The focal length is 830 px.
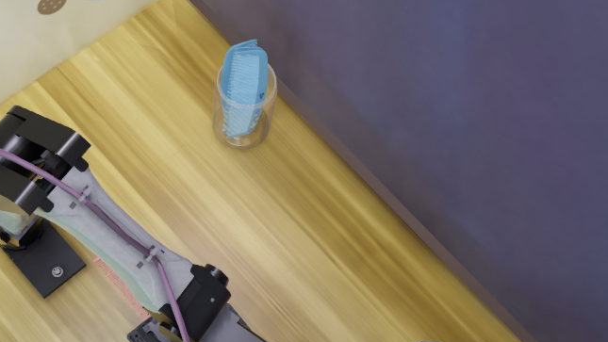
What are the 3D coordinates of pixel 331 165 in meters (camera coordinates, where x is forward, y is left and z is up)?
(1.312, -0.043, 0.009)

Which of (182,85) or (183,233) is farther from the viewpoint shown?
(182,85)

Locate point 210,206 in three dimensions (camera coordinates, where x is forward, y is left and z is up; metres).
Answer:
(1.260, 0.142, -0.054)

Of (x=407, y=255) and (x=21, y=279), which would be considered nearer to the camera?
(x=21, y=279)

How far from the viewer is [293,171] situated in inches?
51.15

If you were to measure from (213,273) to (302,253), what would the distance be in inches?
13.67

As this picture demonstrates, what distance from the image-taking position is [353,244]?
126.8cm

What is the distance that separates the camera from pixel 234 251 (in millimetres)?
1239

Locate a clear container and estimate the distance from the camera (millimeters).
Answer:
[241, 124], 1205 millimeters

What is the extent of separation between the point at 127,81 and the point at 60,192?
54.7 cm

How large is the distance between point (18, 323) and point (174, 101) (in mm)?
409

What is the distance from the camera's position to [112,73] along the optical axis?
132.2cm

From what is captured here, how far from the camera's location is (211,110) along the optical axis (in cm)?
132.0

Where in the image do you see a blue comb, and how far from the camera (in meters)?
(257, 81), 1.209 meters

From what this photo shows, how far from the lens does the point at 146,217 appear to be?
1241mm

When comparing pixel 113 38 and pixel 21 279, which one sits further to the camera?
pixel 113 38

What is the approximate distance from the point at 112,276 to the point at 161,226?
102 mm

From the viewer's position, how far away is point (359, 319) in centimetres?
122.5

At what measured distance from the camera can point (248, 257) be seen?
4.063 ft
